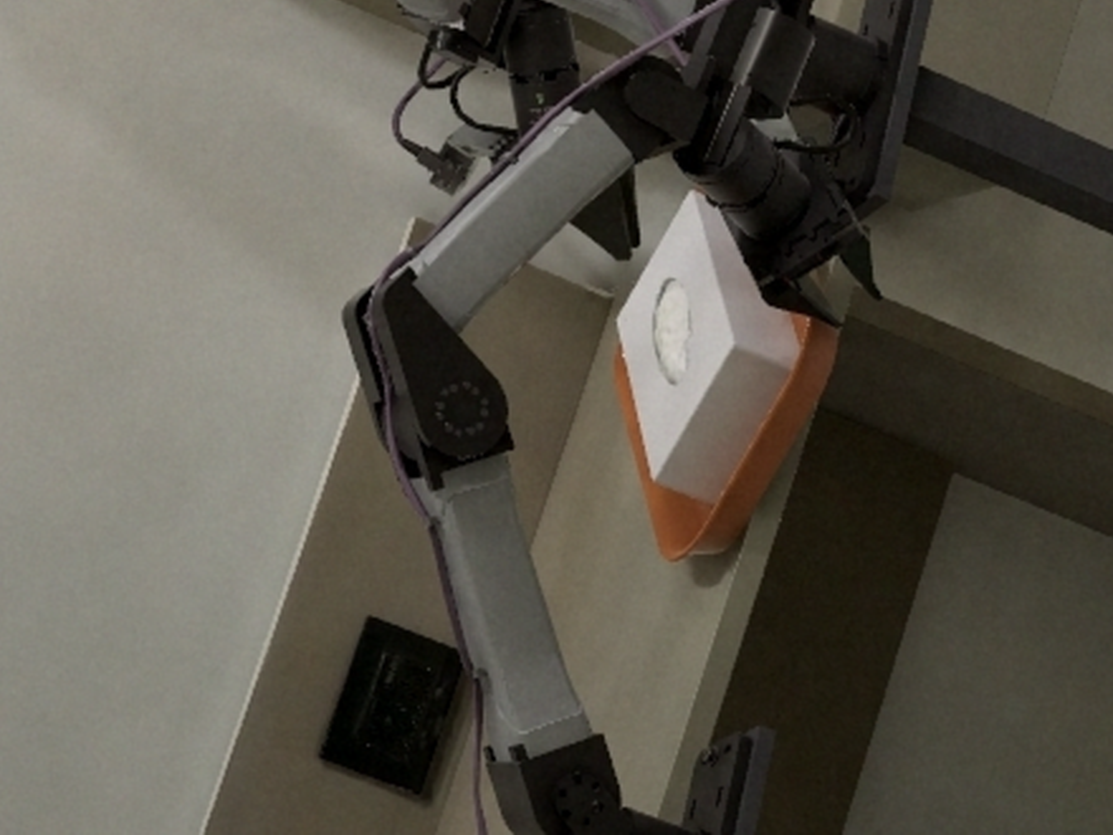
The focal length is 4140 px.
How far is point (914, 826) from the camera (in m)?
3.499
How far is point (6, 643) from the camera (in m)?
3.270
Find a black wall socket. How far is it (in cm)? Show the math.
Location: (428, 722)
Edge pixels: (368, 776), (417, 632)
Apparent span = √((417 - 368)² + (776 - 632)²) = 152 px
Real span ≈ 12.3 cm
Distance = focal length · real span / apparent span = 4140 · 12.3 / 152 = 335.0 cm
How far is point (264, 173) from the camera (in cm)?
338.8
